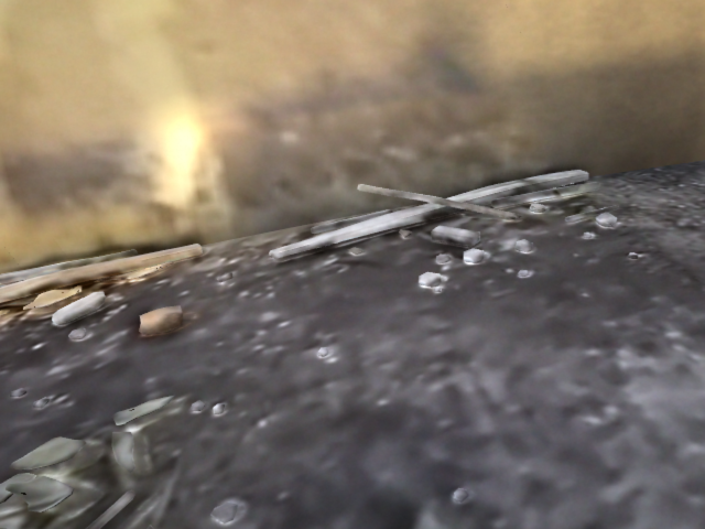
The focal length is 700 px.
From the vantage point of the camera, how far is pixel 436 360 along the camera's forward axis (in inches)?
11.76

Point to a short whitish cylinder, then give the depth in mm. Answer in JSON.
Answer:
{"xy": [94, 304], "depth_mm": 385}

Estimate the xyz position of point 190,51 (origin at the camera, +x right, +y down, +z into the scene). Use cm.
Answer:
(-9.8, -12.8, 42.1)

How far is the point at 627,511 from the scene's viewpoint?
0.690 feet

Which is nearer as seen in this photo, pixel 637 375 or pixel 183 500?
pixel 183 500

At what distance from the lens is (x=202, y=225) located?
45.6cm

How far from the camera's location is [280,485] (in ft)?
0.789

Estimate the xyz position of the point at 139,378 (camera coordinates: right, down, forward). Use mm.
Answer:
(-96, 52, 317)

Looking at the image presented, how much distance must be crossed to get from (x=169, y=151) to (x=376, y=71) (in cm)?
14.0

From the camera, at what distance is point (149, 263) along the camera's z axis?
433 millimetres

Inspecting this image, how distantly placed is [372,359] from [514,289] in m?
0.089

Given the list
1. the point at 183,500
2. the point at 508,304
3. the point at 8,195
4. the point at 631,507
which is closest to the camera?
the point at 631,507

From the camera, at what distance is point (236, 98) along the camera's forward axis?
17.13 inches

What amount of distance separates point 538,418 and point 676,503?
56mm

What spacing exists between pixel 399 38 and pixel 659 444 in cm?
30.0

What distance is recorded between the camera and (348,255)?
16.30 inches

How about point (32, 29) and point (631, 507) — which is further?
point (32, 29)

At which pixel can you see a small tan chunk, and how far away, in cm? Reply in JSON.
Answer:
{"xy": [152, 319], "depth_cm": 34.9}

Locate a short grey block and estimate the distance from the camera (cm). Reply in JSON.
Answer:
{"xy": [448, 233], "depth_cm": 40.7}

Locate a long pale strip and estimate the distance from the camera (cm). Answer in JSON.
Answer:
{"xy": [408, 216], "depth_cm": 43.9}

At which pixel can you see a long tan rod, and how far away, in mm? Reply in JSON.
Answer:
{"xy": [68, 276], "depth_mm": 419}

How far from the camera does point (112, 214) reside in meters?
0.442
